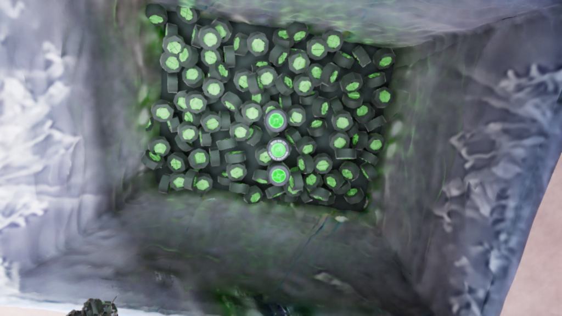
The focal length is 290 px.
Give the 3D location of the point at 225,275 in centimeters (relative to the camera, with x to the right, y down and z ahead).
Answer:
(-8.6, 18.0, 45.3)

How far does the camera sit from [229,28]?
63.3 cm

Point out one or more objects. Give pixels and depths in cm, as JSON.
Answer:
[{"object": "plain dark tire", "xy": [285, 122], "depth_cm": 62.3}, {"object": "black tire", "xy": [273, 157], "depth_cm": 63.7}, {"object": "wheels", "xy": [196, 104], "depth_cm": 65.9}]

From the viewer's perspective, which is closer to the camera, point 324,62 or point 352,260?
point 352,260

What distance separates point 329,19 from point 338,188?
38.9 cm

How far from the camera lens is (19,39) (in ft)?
1.15

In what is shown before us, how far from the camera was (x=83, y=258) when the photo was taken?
1.459 feet

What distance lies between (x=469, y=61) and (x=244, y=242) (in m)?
0.48

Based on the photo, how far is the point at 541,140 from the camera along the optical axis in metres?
0.34

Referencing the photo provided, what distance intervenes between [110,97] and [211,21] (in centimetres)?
29.9

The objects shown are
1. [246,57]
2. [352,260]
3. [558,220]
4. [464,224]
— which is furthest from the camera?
[558,220]

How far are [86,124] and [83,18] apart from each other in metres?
0.16

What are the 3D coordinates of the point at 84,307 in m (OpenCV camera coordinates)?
(-0.050, 0.038, 0.075)

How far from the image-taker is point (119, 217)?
56.1cm

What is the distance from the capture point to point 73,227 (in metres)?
0.47

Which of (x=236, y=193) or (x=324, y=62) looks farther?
(x=236, y=193)

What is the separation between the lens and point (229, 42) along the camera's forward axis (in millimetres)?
694

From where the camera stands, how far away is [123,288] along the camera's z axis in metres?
0.40
